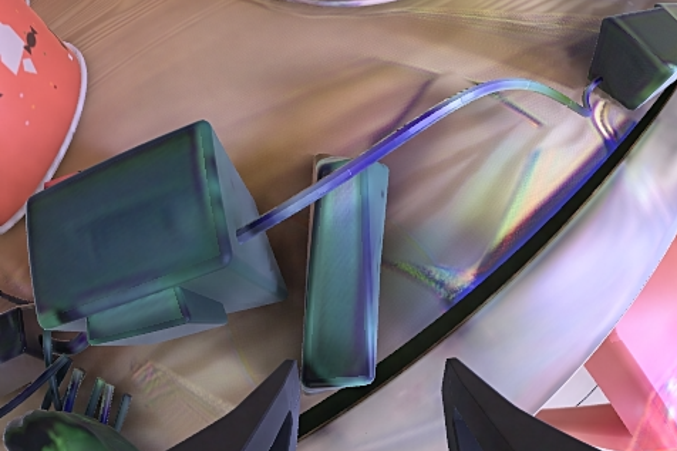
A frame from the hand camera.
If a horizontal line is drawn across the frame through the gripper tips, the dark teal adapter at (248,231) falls above it.
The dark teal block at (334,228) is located 5.4 centimeters from the end effector's fingertips.
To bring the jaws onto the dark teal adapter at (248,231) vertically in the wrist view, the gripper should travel 3.9 centimeters up.
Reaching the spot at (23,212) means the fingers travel 19.8 centimeters to the left, 1.8 centimeters up and 6.7 centimeters forward.
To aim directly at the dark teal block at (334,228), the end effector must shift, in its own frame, up.
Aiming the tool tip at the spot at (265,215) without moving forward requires 2.9 centimeters to the left and 4.3 centimeters up.
